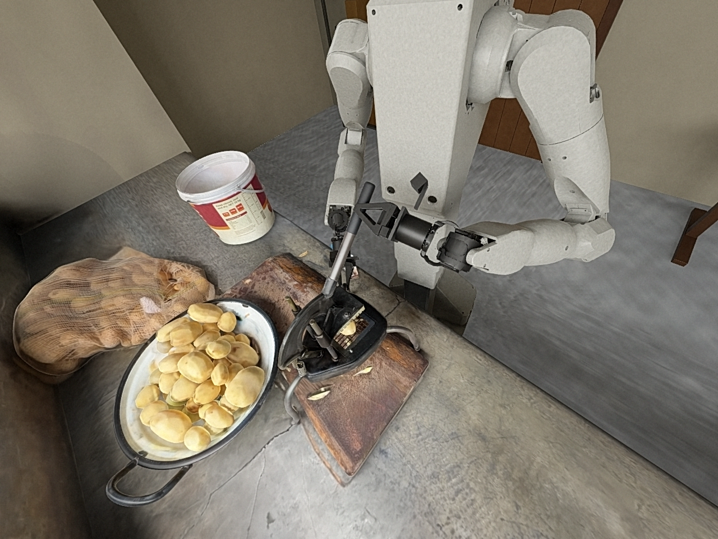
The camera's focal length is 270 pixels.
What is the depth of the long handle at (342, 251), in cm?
55.6
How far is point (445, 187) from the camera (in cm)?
66.6
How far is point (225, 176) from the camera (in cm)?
125.7
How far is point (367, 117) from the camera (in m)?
0.902
